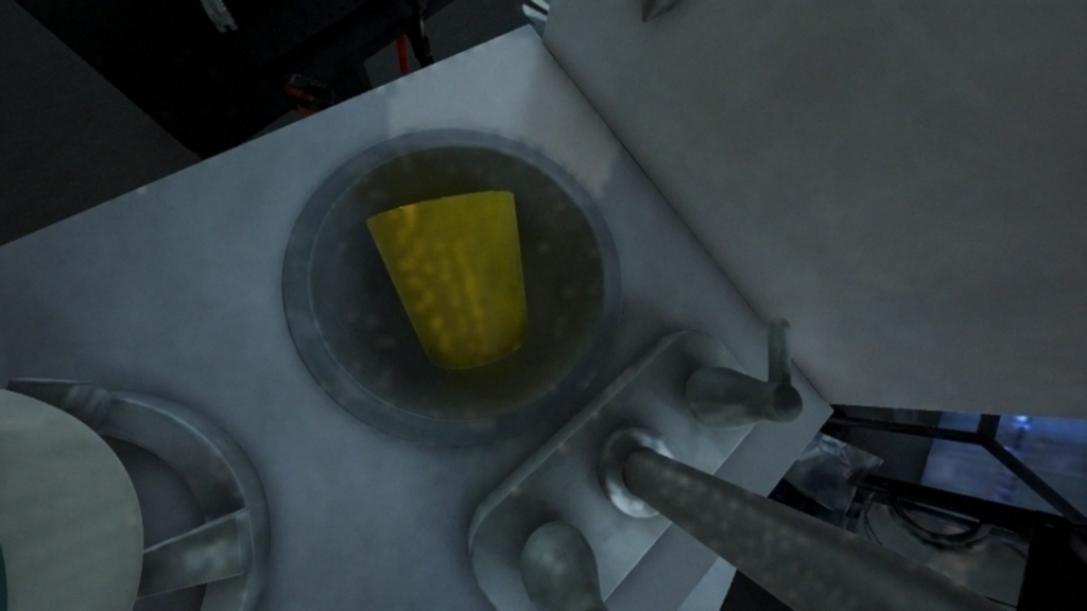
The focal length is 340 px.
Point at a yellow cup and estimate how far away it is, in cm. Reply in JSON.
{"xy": [465, 271], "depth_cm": 15.7}
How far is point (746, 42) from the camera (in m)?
0.131
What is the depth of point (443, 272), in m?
0.155
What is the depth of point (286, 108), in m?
0.518
